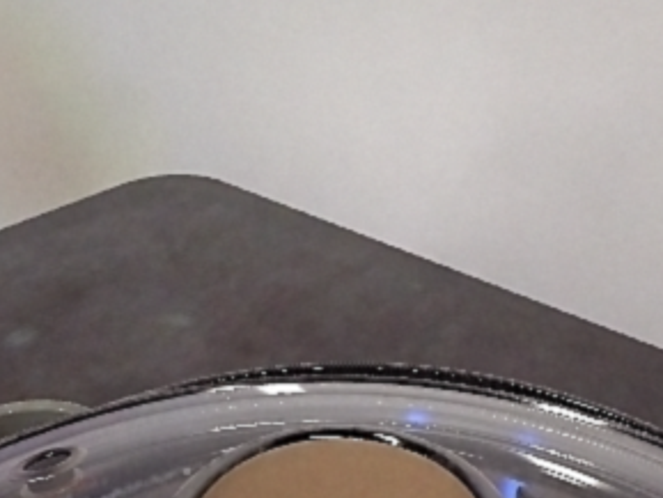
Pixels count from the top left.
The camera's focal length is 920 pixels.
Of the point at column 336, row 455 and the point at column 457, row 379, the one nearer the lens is the point at column 336, row 455.
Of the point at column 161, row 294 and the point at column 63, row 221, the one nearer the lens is the point at column 161, row 294.
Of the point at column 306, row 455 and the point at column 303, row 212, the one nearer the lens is the point at column 306, row 455.
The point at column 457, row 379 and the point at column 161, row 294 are 33.3 cm apart.
